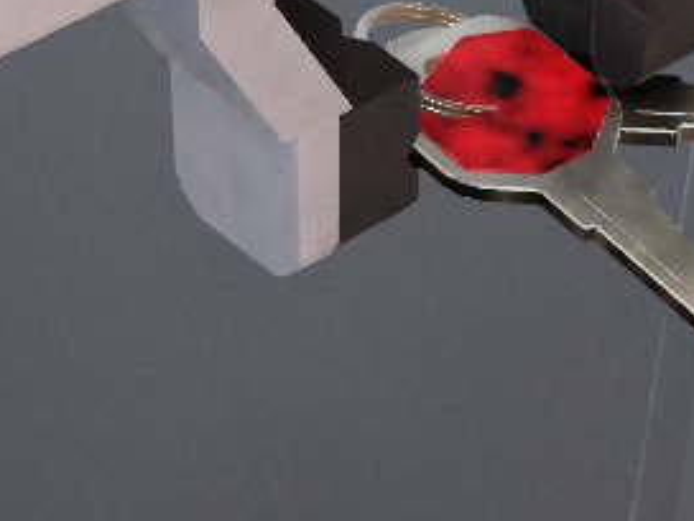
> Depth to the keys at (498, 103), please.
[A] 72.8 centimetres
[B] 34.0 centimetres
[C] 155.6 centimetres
[B] 34.0 centimetres
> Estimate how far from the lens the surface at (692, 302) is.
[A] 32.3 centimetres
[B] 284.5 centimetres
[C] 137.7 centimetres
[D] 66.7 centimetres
[A] 32.3 centimetres
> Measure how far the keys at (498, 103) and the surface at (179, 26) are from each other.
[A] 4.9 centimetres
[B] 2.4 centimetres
[A] 4.9 centimetres
